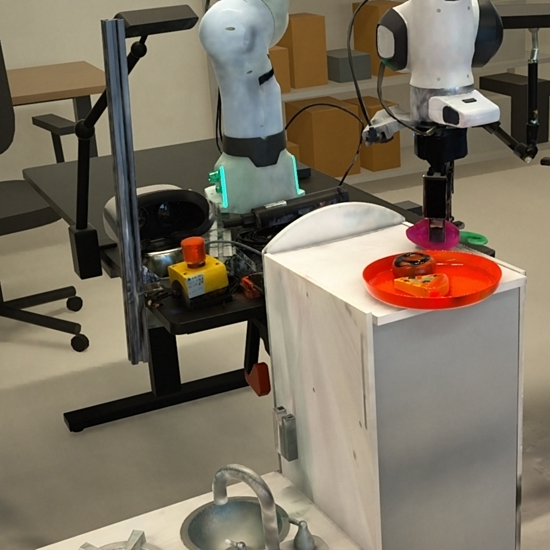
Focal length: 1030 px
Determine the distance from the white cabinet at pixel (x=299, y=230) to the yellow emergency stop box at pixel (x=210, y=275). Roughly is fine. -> 0.2 meters
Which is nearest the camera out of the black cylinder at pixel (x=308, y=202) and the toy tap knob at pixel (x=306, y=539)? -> the toy tap knob
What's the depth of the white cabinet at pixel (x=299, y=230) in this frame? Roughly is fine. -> 1.5 meters
